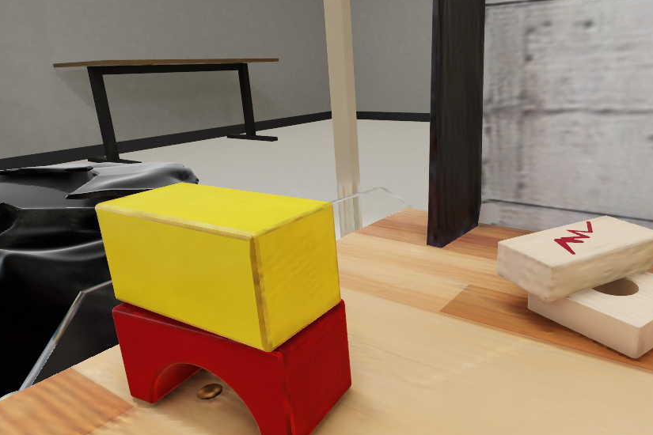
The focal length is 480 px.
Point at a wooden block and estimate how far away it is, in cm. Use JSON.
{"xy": [572, 263], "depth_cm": 16.5}
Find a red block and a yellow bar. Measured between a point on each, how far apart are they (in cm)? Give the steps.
Red block: at (157, 344), depth ~ 12.9 cm
Yellow bar: at (263, 295), depth ~ 10.5 cm
Gap across the image ~ 4.0 cm
Depth gap = 12.9 - 10.5 = 2.4 cm
Straight-line distance = sqrt(gap across the image**2 + depth gap**2) = sqrt(4.0**2 + 2.4**2) = 4.7 cm
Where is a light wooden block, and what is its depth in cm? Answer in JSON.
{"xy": [615, 309], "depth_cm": 16.0}
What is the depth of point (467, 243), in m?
0.258
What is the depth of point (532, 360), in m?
0.155
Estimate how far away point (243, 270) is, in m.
0.105
